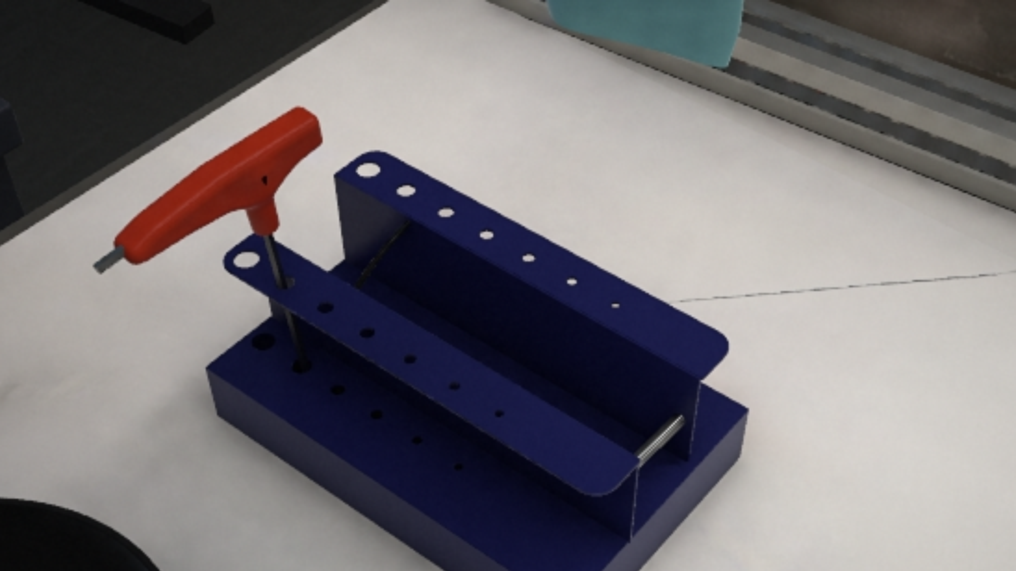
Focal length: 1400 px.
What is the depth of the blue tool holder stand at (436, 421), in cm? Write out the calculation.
Physical size ≈ 13.3 cm
Edges: (369, 520), (558, 244)
Apparent size = √((558 − 369)² + (520 − 244)²) = 335 px
Depth = focal length × physical size ÷ apparent size = 1400 × 13.3 ÷ 335 = 55.6 cm
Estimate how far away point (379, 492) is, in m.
0.55
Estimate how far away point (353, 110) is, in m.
0.74
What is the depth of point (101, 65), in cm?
215.6
